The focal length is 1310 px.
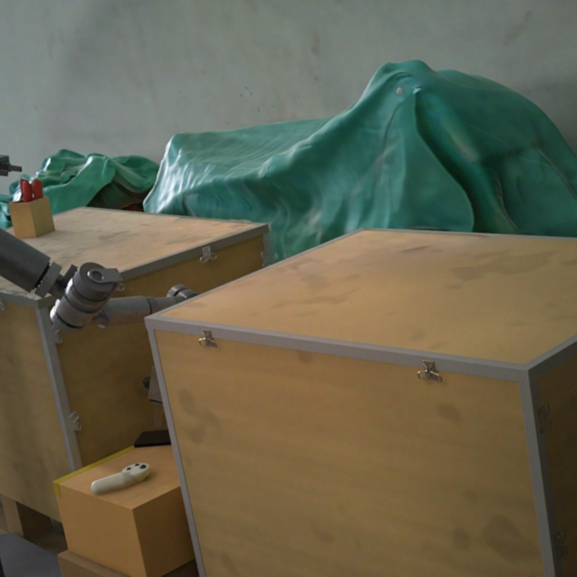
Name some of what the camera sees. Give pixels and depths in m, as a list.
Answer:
- black phone [149, 440]: 3.020 m
- wooden holder box [22, 218]: 3.625 m

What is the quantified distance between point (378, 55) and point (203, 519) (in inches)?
60.37

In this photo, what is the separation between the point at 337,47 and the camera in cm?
376.0

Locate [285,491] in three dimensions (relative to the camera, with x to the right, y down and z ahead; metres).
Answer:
(-0.006, 0.379, 2.454)

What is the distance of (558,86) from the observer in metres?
3.18

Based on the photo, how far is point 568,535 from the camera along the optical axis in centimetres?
205.6

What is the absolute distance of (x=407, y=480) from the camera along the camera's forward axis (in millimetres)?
2208

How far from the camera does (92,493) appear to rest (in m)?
2.79

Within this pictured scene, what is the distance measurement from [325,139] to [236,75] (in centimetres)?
109.1

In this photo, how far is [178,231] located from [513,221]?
92.6 centimetres

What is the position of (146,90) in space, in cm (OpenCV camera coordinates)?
(-49.7, -69.5, 459.7)

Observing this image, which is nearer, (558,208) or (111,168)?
(558,208)

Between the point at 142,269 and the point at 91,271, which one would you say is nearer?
the point at 91,271

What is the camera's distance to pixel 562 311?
2.18m

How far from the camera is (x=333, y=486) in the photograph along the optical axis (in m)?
2.35

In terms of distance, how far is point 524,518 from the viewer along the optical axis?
204.4 centimetres

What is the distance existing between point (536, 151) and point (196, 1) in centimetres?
169.2

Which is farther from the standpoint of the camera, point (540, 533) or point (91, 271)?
point (91, 271)
